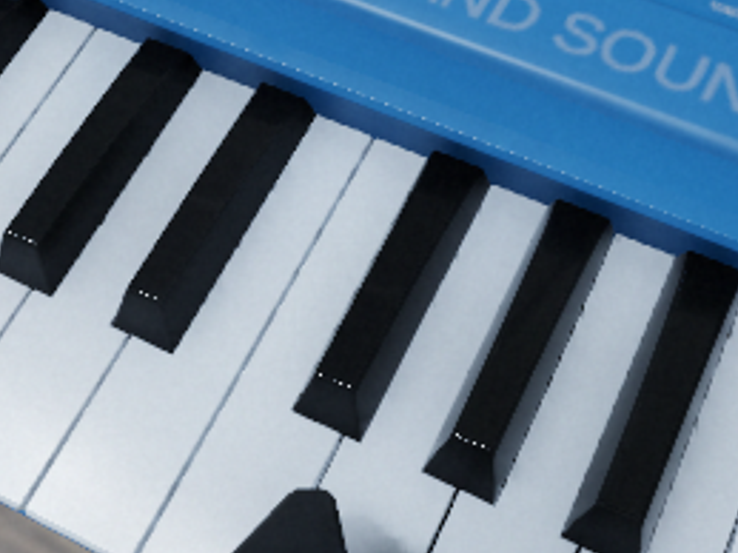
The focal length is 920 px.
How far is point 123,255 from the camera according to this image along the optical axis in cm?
13.1

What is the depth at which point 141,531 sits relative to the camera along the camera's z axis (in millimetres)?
116

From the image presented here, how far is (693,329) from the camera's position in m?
0.114

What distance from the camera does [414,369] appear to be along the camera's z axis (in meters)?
0.121

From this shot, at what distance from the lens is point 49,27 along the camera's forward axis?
5.86 inches

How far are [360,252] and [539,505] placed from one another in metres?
0.042

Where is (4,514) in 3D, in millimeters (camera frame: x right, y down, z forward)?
(-58, 38, 150)

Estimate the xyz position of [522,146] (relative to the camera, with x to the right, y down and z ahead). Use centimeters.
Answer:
(2.1, -1.7, 12.2)

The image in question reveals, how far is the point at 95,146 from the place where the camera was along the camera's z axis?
0.132 metres

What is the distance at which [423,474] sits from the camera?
4.53 inches

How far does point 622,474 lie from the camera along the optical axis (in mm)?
107

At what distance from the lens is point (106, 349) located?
0.413ft

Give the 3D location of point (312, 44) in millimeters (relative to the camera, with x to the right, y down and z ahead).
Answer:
(-8, -33, 132)
